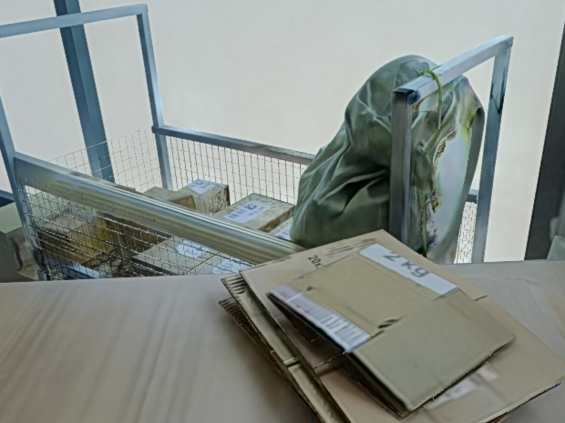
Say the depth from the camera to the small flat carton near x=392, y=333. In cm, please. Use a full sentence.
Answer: Measured from the camera, the small flat carton near x=392, y=333 is 52.1 cm away.
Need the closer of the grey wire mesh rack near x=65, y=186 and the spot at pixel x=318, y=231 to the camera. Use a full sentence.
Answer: Depth-wise, of the grey wire mesh rack near x=65, y=186 and the spot at pixel x=318, y=231, the nearer is the spot at pixel x=318, y=231.
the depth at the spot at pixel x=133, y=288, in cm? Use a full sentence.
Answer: The z-distance from the camera to the spot at pixel x=133, y=288 is 75.8 cm.
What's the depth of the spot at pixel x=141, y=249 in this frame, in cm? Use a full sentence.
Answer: From the lens, the spot at pixel x=141, y=249 is about 157.1 cm away.
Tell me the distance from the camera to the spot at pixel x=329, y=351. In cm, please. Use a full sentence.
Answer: The spot at pixel x=329, y=351 is at a depth of 53.5 cm.
